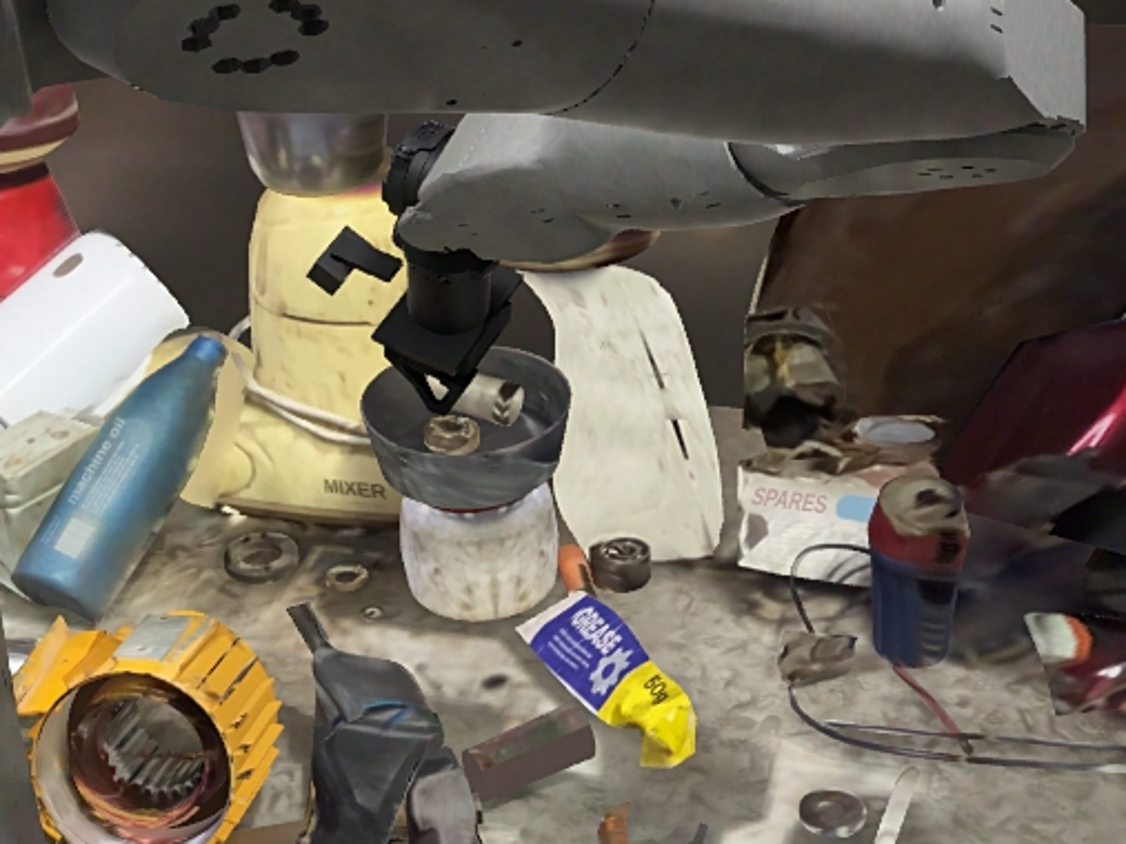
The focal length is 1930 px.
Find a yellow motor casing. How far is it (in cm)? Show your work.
Pixel: (158, 822)
Edge pixels: (33, 748), (277, 738)
Span in the image = √((277 − 33)² + (748 − 738)²) = 244 px
Physical span ≈ 15.7 cm
Depth = focal length × physical span ÷ span in the image = 1930 × 15.7 ÷ 244 = 124.2 cm
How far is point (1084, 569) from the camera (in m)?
1.450
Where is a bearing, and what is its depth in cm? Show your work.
Pixel: (625, 563)
Edge pixels: (588, 561), (650, 561)
Span in the image = 650 − 588 = 62 px
Physical span ≈ 4.8 cm
Depth = focal length × physical span ÷ span in the image = 1930 × 4.8 ÷ 62 = 149.4 cm
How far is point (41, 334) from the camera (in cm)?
159.3
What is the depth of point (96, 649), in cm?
127.4
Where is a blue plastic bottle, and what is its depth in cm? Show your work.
Pixel: (85, 580)
Edge pixels: (52, 605), (201, 357)
Span in the image = √((201 − 52)² + (605 − 357)²) = 289 px
Physical span ≈ 23.2 cm
Depth = focal length × physical span ÷ span in the image = 1930 × 23.2 ÷ 289 = 154.9 cm
